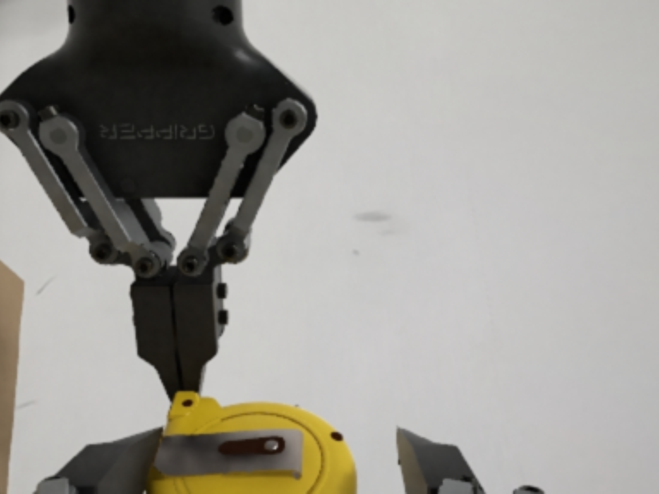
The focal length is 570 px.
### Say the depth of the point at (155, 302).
18.3 centimeters

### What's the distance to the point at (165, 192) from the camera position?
17.0 centimeters

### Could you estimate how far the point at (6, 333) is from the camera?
27.1 centimeters

